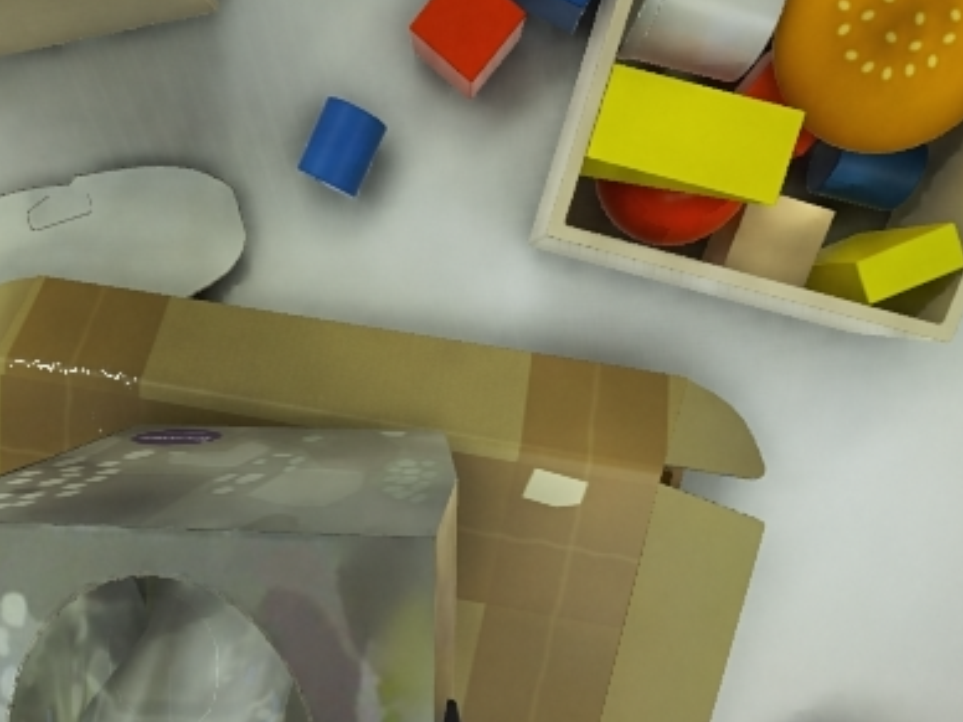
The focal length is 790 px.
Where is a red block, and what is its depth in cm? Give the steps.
Pixel: (445, 40)
Edges: (431, 0), (503, 59)
Apparent span = √((503 - 431)² + (59 - 0)²) = 93 px
True span ≈ 3.4 cm
Distance from the camera = focal length × true span / apparent span = 790 × 3.4 / 93 = 28.9 cm
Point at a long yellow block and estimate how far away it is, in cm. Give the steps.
Pixel: (646, 117)
Edges: (596, 118), (786, 166)
Apparent span = √((786 - 596)² + (166 - 118)²) = 196 px
True span ≈ 6.0 cm
Distance from the camera = focal length × true span / apparent span = 790 × 6.0 / 196 = 24.2 cm
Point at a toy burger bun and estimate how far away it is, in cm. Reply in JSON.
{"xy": [927, 6], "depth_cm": 23.9}
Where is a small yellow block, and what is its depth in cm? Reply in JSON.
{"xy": [899, 269], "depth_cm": 24.5}
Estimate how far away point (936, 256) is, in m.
0.244
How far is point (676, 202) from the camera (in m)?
0.263
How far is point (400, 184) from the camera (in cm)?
31.6
